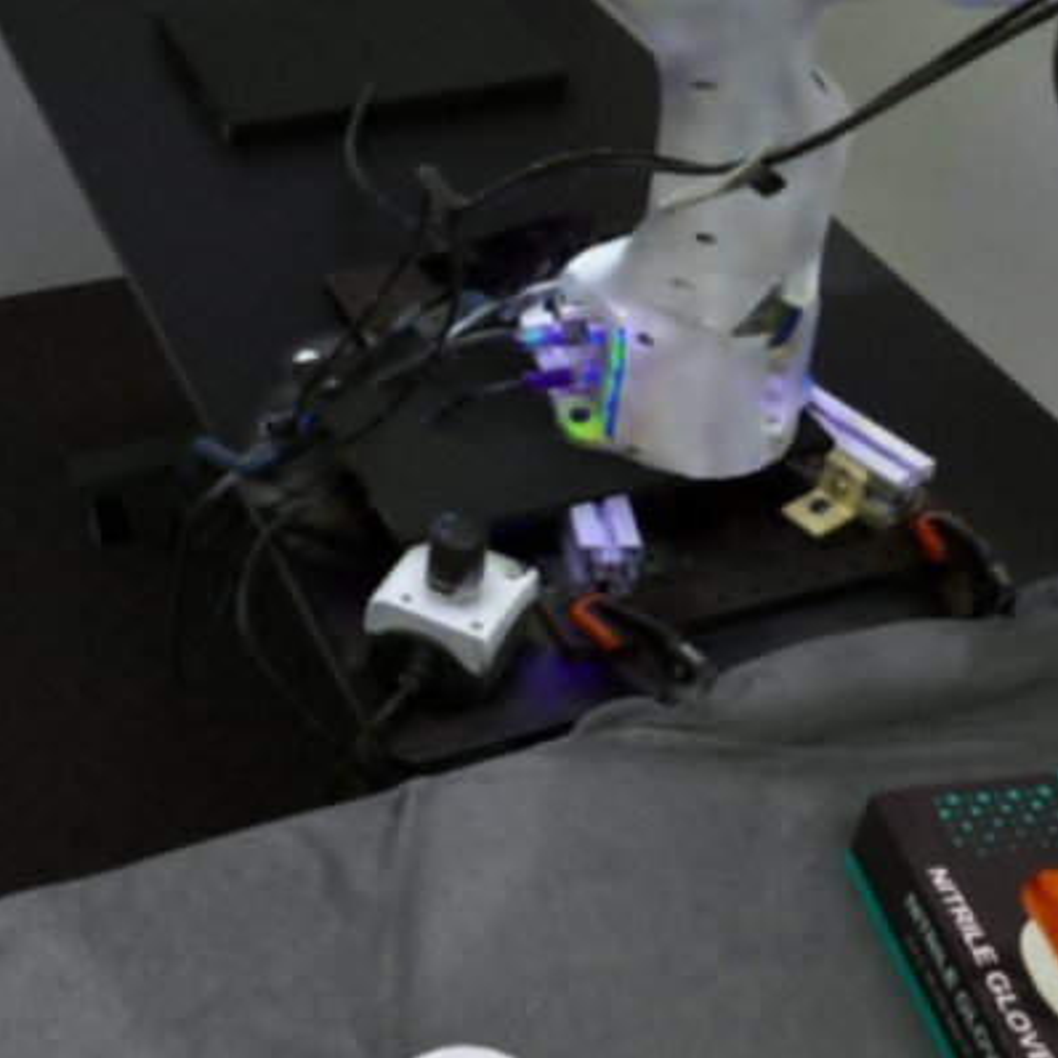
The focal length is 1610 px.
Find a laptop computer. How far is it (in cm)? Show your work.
Location: (357, 35)
Edges: (186, 77), (528, 31)
Size in the image = √((528 − 186)² + (77 − 31)²) = 345 px
Real size ≈ 34.5 cm
Depth = focal length × real size ÷ size in the image = 1610 × 34.5 ÷ 345 = 161.0 cm
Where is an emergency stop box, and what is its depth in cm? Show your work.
Location: (429, 623)
Edges: (393, 567), (512, 656)
Size in the image = √((512 − 393)² + (656 − 567)²) = 149 px
Real size ≈ 9.3 cm
Depth = focal length × real size ÷ size in the image = 1610 × 9.3 ÷ 149 = 100.5 cm
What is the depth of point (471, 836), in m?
0.925
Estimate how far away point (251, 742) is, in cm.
194.8
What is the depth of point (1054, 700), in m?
1.009
